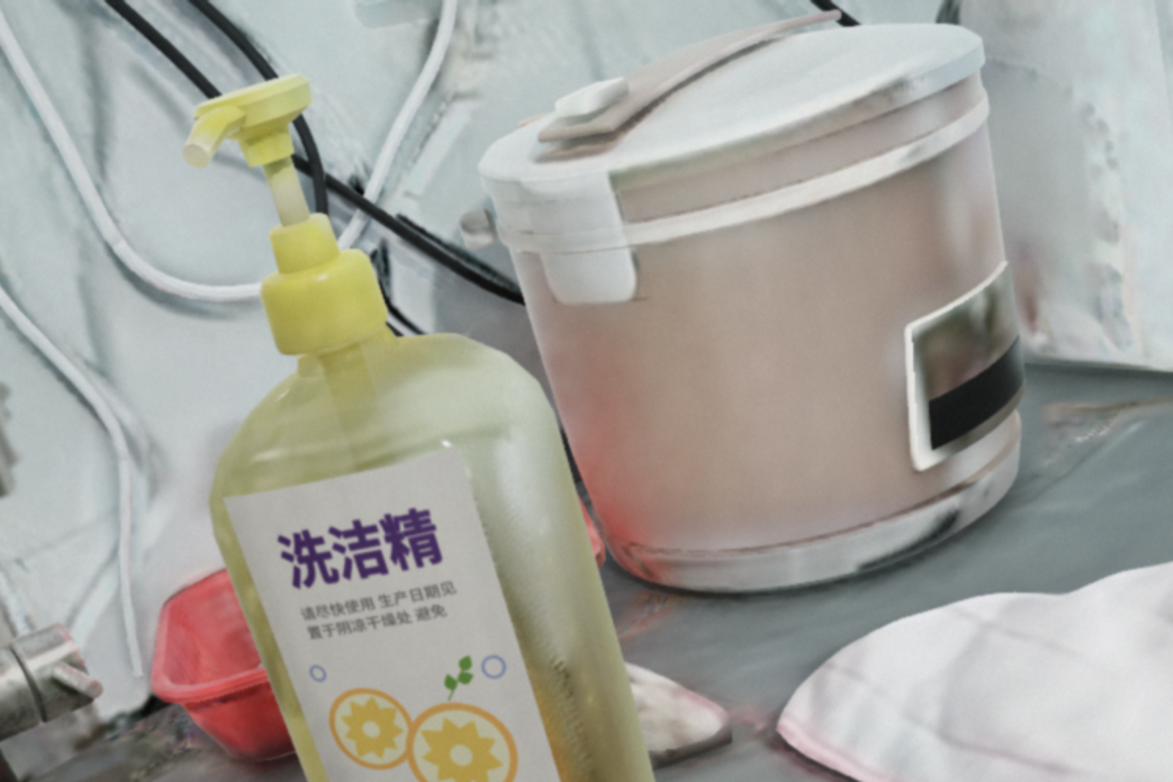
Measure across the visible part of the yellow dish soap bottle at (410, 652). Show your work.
Actual size ≈ 11.2 cm
Edge pixels: (273, 691), (606, 598)
Size in pixels = √((606 - 273)² + (691 - 598)²) = 346 px
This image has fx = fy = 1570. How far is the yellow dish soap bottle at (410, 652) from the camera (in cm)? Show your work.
Depth = focal length × actual size / size in pixels = 1570 × 11.2 / 346 = 50.8 cm
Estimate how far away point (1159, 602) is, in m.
0.566
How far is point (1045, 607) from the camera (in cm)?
59.0
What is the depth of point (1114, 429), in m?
0.788
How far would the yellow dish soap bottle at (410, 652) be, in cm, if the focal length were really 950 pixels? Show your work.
Depth = focal length × actual size / size in pixels = 950 × 11.2 / 346 = 30.8 cm
